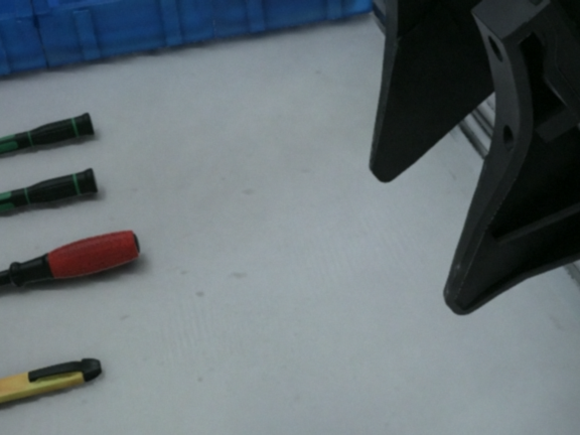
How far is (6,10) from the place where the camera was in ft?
3.05

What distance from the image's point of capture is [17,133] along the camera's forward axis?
0.71m

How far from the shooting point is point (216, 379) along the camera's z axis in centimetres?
50.2

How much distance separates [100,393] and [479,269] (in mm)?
265

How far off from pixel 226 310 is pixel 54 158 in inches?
9.17

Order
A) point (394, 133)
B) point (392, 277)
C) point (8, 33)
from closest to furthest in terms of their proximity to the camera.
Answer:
point (394, 133)
point (392, 277)
point (8, 33)

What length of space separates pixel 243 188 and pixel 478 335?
21.5cm

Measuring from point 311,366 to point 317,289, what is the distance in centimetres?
6.4

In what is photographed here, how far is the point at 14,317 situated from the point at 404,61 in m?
0.31

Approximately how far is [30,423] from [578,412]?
0.953ft

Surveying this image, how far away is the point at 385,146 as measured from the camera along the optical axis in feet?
1.27

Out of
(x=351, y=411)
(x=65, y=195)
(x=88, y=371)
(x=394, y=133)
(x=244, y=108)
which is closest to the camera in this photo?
(x=394, y=133)

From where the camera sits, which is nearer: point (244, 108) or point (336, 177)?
point (336, 177)

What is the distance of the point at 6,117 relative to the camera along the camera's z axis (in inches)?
29.79

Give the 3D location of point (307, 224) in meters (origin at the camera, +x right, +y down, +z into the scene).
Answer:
(0.012, 0.004, 0.607)

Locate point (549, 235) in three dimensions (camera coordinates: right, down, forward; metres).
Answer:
(0.091, 0.006, 0.312)

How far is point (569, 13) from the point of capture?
0.28 meters

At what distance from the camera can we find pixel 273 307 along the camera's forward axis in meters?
0.54

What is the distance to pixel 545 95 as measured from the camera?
265 mm

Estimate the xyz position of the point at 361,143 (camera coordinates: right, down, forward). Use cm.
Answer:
(5.5, -5.6, 68.2)

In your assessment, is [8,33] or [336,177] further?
[8,33]

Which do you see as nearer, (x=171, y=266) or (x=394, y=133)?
(x=394, y=133)

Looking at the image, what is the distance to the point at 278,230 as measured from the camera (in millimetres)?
605
